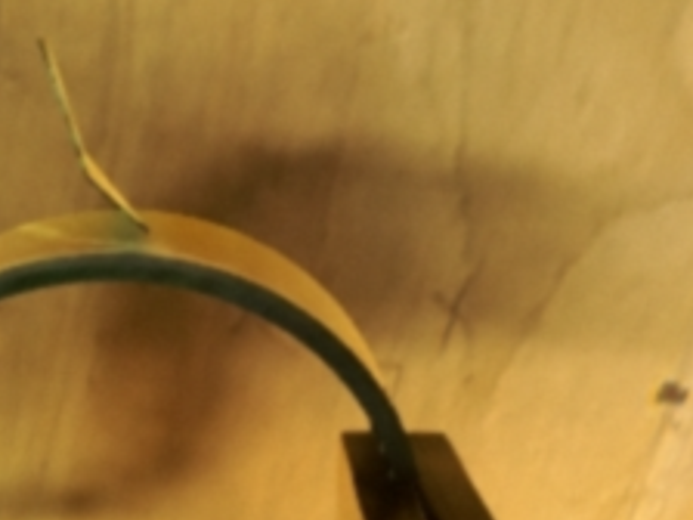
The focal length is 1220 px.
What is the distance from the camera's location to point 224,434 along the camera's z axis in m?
0.232

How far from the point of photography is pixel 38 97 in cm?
20.9

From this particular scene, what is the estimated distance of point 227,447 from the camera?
23.3cm

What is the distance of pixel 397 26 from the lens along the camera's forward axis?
0.219 metres

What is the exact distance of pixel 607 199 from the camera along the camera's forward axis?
0.235 metres

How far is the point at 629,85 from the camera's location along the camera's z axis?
0.230 metres

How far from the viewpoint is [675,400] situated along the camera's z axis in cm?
24.8

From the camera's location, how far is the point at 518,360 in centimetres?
23.9

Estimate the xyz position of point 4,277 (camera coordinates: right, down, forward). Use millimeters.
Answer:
(-38, 2, 132)

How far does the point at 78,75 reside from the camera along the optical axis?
210mm

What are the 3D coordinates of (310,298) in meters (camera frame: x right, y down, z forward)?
(-0.005, 0.005, 0.150)

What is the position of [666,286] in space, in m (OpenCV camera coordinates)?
(0.059, 0.006, 0.241)

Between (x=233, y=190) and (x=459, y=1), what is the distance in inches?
1.96
